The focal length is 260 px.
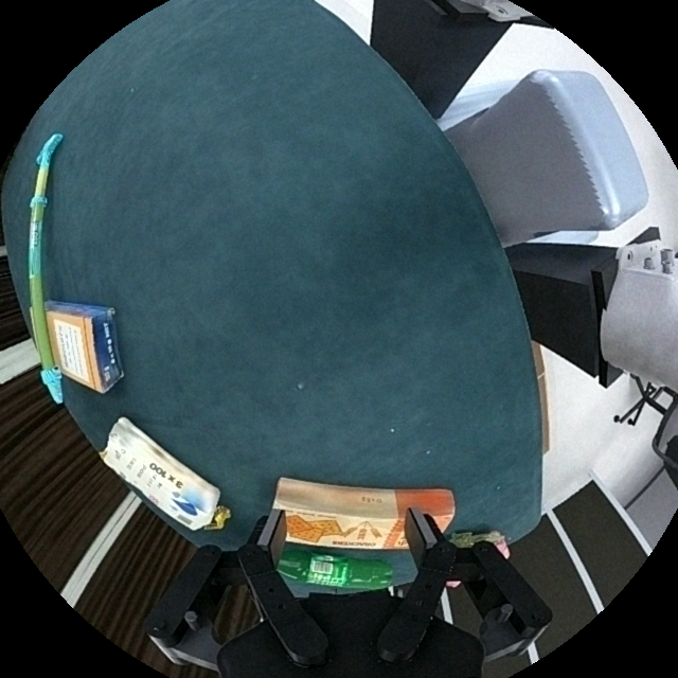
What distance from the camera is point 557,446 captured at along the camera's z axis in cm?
118.6

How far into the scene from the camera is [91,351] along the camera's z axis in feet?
0.668

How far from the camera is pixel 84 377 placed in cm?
21.7

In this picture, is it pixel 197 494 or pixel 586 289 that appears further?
pixel 197 494

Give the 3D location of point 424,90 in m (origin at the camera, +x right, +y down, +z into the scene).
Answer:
(0.153, -0.445, 0.298)

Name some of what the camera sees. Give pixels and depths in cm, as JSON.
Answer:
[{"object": "green plastic bottle", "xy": [370, 577], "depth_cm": 31.2}]

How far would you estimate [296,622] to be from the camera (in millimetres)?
44

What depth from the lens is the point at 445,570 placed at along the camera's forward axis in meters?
0.070

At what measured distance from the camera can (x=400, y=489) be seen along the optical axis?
28.8cm

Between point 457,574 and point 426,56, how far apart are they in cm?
52.2

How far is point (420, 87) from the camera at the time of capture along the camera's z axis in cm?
28.4

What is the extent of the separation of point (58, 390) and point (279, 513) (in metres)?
0.354

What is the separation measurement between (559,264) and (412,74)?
37.6 centimetres

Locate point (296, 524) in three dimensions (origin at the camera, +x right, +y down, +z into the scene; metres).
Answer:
(-0.052, 0.227, 0.259)

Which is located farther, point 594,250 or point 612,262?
point 594,250

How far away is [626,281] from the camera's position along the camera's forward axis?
0.522 feet

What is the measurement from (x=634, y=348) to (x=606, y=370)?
7.3 cm

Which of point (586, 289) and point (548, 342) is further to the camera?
point (548, 342)
